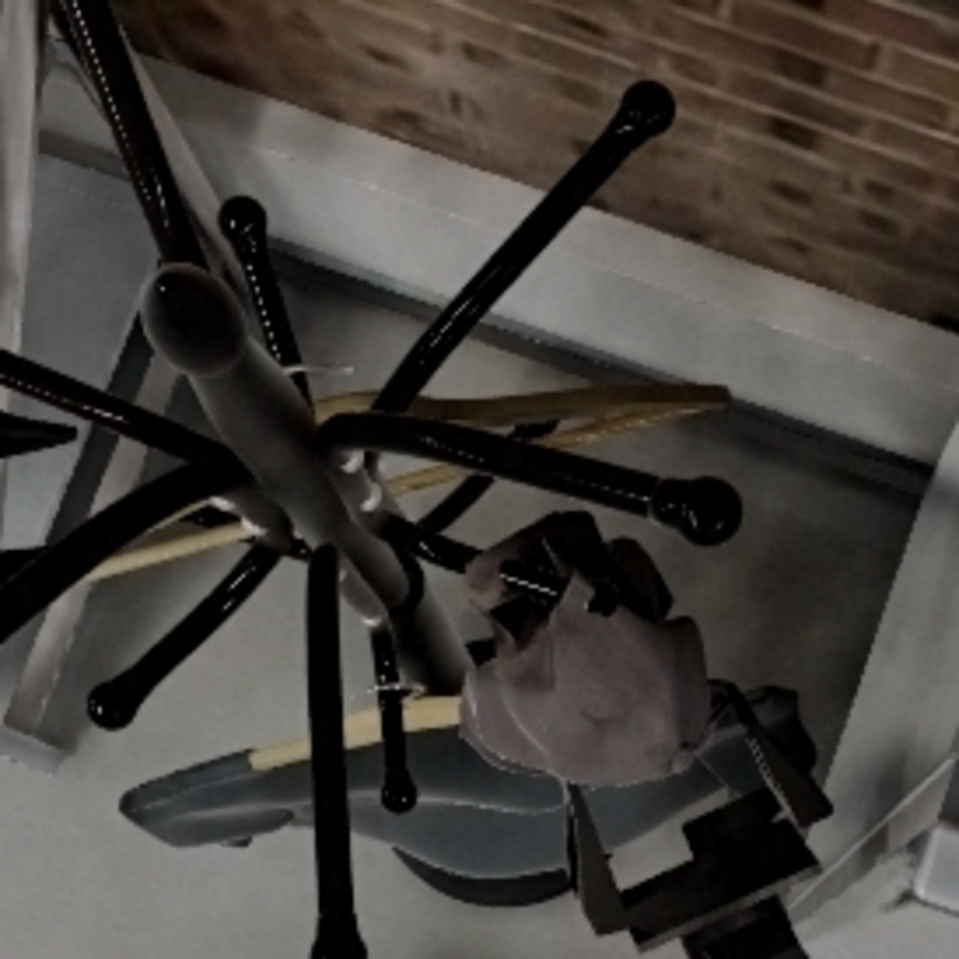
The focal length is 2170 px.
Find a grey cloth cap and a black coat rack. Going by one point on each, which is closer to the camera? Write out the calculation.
Grey cloth cap: pixel (558, 719), depth ~ 100.7 cm
Black coat rack: pixel (246, 397), depth ~ 68.8 cm
Comparison: 68.8 < 100.7
Closer to the camera: black coat rack
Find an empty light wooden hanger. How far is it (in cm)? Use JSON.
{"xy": [677, 404], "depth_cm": 120.1}
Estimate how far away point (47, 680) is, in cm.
224.5
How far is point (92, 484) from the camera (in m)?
2.384
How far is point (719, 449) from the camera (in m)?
2.395
